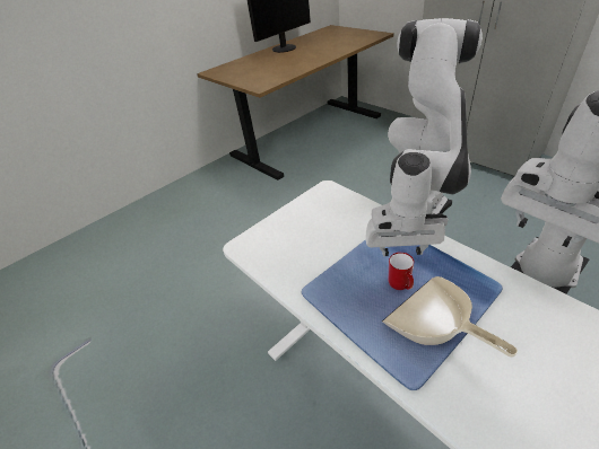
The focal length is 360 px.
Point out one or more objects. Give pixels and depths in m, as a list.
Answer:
- beige dustpan (443, 304): 0.992 m
- red cup (399, 262): 1.059 m

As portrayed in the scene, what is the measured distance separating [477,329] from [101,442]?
1.59 m

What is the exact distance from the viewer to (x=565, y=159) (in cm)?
61.7

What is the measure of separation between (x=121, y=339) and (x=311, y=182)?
5.458ft

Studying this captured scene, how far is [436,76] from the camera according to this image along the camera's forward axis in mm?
864

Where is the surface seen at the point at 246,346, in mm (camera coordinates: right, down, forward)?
(-261, 614, 1793)

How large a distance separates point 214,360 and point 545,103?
239.6 centimetres

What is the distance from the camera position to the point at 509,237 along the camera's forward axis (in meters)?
2.15

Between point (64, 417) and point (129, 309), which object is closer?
point (64, 417)

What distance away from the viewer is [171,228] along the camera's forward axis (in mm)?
2575

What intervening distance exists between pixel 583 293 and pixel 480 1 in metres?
1.75

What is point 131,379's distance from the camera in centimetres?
173.2

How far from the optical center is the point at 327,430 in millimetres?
1459

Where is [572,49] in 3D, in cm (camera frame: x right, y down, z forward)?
(155.0, -99.5, 203.1)

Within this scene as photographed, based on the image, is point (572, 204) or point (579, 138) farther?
point (572, 204)

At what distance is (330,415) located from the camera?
1.50 metres

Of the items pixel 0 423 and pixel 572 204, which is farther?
pixel 0 423

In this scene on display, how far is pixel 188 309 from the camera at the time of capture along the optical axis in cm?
201.2
